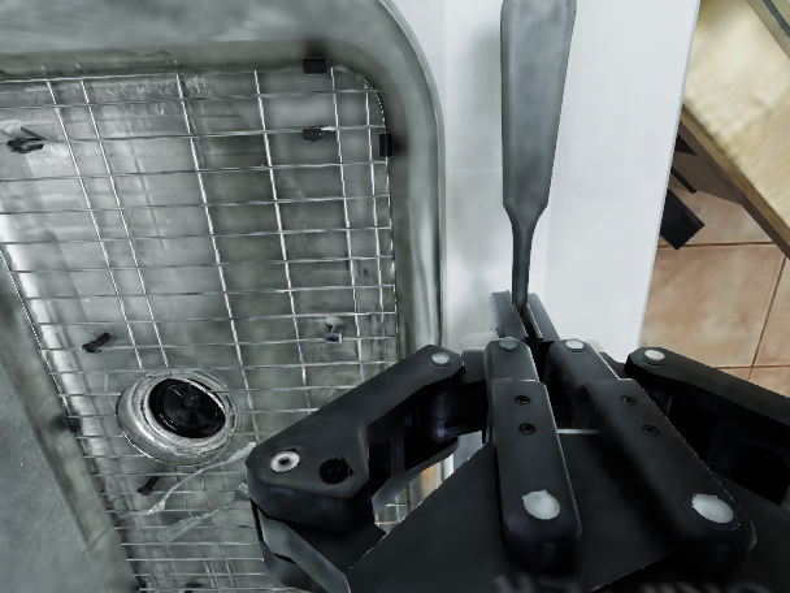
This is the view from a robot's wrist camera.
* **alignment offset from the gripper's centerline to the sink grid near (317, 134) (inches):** left 4.6; up 1.6
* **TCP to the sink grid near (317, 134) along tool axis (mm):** 246
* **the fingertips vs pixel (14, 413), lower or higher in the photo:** higher
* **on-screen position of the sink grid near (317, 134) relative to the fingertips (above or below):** above
